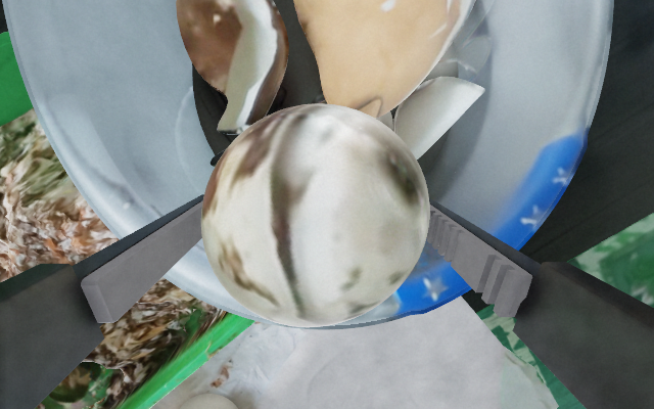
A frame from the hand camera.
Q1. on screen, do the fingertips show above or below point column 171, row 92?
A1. below

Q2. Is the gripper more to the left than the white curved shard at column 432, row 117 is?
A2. yes

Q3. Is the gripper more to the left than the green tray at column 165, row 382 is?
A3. no

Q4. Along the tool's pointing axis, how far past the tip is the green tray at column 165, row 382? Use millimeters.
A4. 80 mm

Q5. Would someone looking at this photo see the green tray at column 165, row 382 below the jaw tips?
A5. yes

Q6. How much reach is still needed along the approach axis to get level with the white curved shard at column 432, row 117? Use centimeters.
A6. 11.7 cm

